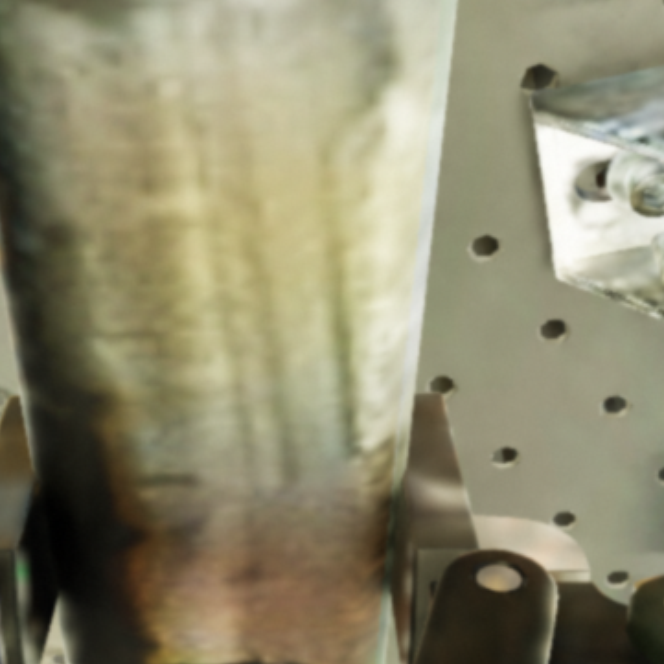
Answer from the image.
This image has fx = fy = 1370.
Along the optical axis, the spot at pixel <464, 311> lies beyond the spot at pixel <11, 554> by 11.9cm.
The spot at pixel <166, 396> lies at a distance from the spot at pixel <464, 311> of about 12.7cm.
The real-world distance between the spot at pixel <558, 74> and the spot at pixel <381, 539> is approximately 9.9cm.
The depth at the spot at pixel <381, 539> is 16.4cm.
